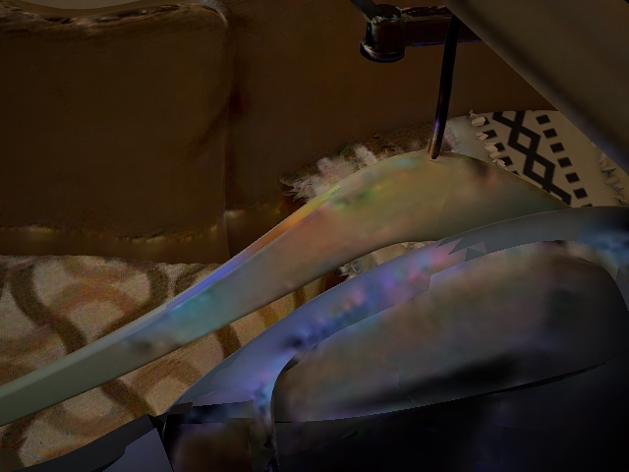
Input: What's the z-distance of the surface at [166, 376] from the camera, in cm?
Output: 180 cm
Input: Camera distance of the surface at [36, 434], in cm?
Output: 174 cm
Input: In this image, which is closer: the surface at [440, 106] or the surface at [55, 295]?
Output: the surface at [440, 106]
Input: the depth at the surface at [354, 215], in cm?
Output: 44 cm
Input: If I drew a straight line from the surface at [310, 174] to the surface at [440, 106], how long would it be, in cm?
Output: 161 cm
